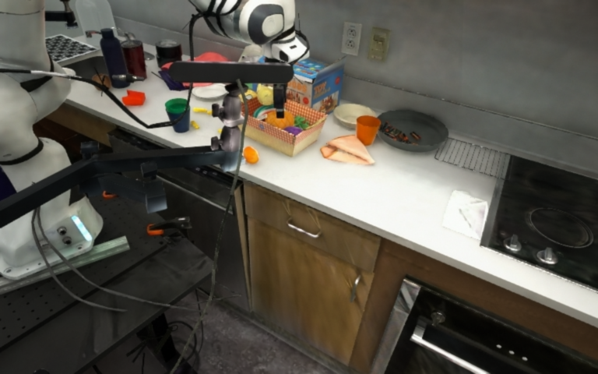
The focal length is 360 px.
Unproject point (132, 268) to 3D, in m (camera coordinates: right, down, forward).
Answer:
(-0.389, 0.190, 0.850)

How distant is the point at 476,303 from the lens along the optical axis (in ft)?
3.019

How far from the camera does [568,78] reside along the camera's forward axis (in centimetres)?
108.7

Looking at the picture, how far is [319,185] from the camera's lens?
3.449 feet

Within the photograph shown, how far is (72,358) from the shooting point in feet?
2.248

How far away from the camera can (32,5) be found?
1.768 ft

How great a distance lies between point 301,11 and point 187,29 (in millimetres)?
659

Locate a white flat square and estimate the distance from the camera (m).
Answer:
(472,219), 0.955 m

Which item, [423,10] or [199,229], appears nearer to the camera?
[423,10]

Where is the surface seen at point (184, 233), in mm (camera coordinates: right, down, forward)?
(-298, 121, 949)

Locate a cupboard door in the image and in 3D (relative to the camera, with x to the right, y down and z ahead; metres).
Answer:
[326,294], at (0.094, 0.362, 1.230)

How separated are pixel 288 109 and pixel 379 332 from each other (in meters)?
0.809

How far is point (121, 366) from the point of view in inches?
58.17

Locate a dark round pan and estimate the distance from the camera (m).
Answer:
[406, 121], 1.371 m

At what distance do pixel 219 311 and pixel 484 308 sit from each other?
3.855 ft

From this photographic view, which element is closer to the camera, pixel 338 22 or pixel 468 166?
pixel 468 166

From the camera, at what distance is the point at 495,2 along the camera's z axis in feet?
3.550

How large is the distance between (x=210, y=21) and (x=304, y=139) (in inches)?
17.25

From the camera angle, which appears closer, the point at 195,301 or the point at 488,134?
the point at 488,134

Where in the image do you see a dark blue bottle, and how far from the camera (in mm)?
[116,51], 1413 mm

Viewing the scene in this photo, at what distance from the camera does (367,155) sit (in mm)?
1168
